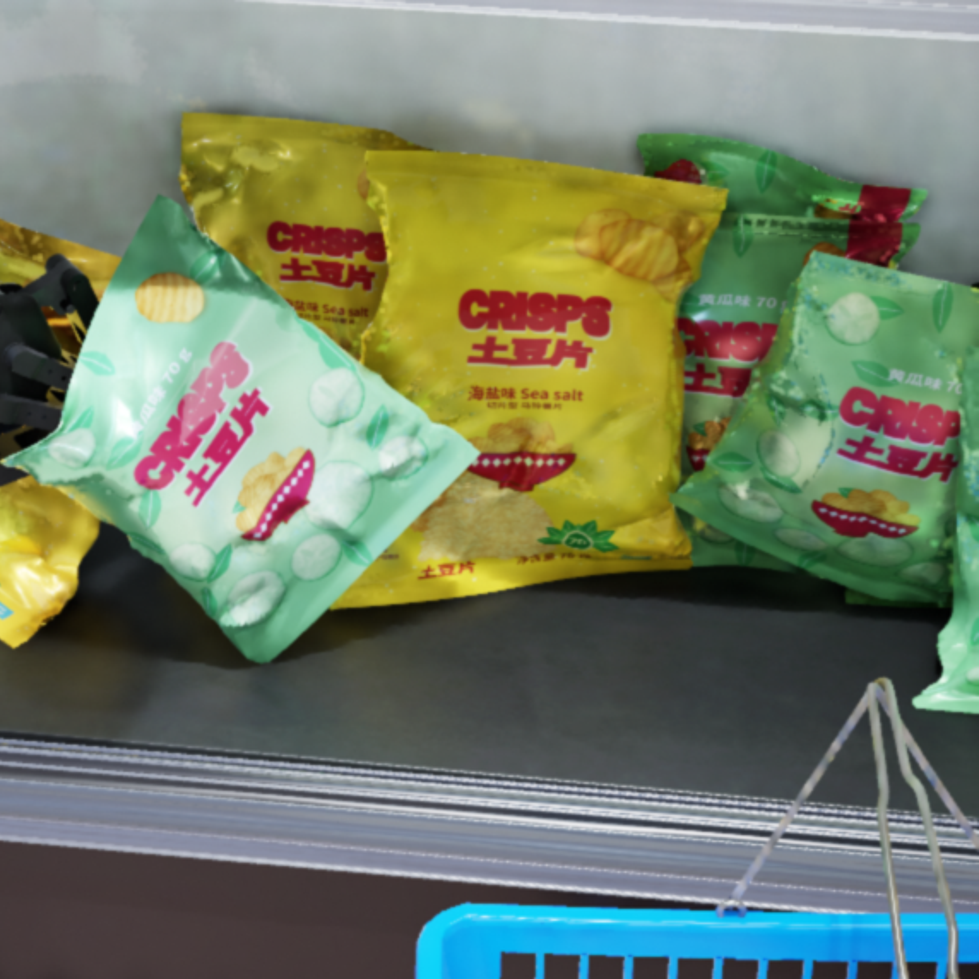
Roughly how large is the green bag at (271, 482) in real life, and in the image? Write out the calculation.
True span ≈ 18.3 cm
Edges: (87, 331), (371, 564)
Span in the image = √((371 - 87)² + (564 - 331)²) = 367 px
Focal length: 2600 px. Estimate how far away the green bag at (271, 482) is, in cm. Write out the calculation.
Depth = focal length · true span / span in the image = 2600 · 18.3 / 367 = 129.6 cm
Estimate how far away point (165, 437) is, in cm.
119.7
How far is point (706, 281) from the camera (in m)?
1.32
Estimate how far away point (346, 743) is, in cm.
125.0
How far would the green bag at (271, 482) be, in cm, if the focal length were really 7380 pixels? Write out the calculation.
Depth = focal length · true span / span in the image = 7380 · 18.3 / 367 = 368.0 cm
